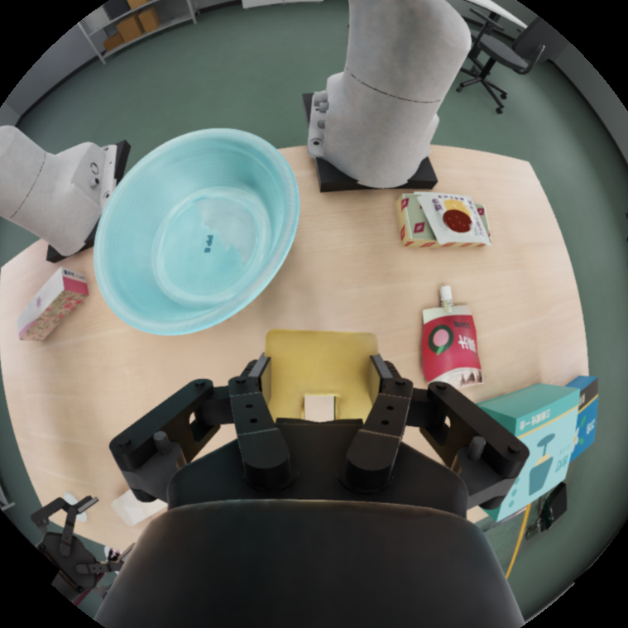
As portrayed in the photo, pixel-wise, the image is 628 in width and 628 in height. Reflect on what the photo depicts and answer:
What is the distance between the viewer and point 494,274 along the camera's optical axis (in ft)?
1.055

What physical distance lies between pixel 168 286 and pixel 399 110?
0.339m

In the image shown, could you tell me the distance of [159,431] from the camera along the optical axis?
0.230 feet

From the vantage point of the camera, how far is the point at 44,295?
0.794ft

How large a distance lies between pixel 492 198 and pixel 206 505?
49.7 centimetres

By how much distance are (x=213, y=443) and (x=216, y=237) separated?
268 millimetres

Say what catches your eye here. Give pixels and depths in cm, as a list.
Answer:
- red diamond patterned box [409,203]: 30.1 cm
- red pouch [457,363]: 27.9 cm
- teal box [491,409]: 25.9 cm
- blue basin [235,188]: 31.5 cm
- white snack packet [445,218]: 28.9 cm

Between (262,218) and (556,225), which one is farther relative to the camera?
(556,225)

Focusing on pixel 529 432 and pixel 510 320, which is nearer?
pixel 529 432

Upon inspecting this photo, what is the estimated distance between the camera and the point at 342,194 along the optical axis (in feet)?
1.070

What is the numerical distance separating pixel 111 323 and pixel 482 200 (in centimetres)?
61.1

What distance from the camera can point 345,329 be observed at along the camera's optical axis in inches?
12.09

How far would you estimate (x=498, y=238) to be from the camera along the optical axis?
12.93 inches

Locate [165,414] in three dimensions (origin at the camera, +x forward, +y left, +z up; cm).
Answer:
(8.0, 5.5, -3.7)

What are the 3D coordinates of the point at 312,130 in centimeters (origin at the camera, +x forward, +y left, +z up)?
(30.7, 0.2, 26.4)

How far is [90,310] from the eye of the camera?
300 millimetres

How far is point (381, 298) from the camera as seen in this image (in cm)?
31.2

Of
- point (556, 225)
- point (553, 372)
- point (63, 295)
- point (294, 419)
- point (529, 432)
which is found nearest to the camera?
point (294, 419)
